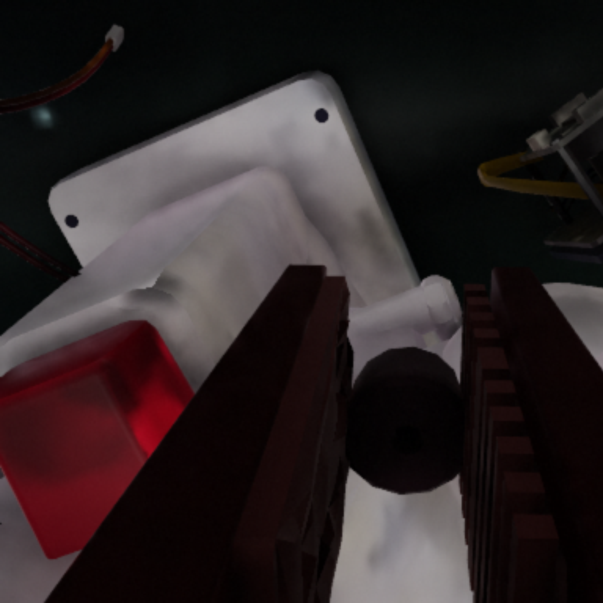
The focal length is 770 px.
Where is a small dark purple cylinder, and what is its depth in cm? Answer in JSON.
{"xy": [405, 398], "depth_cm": 7.2}
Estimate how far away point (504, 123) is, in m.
0.271
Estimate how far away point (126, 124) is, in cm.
27.1
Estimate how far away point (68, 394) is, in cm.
13.4
